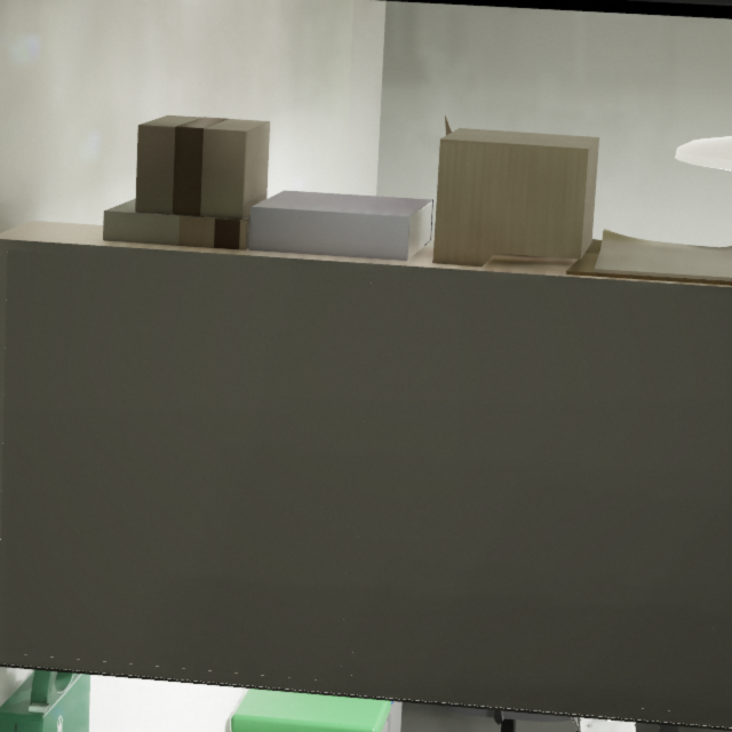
Say whether the grey box at pixel (304,223) is located less than 8m from the camera that shot this. Return a boolean. True
camera to the carton at pixel (526,200) distance pls
Reply in plain English. The camera depth at the carton at pixel (526,200) is 3.98m.
Camera-to-cardboard box at pixel (173,227) range? Reply in plain English. The z-distance from the camera to the cardboard box at pixel (173,227) is 4.08m.
How far into the scene is the thin sheet at pixel (681,259), counting from the camera? Reply in plain English. The thin sheet at pixel (681,259) is at a depth of 4.14m.
For the log: distance between the thin sheet at pixel (681,259) and the spot at pixel (462,130)? Reply in plain English. The 3D distance between the thin sheet at pixel (681,259) and the spot at pixel (462,130) comes to 0.42m.
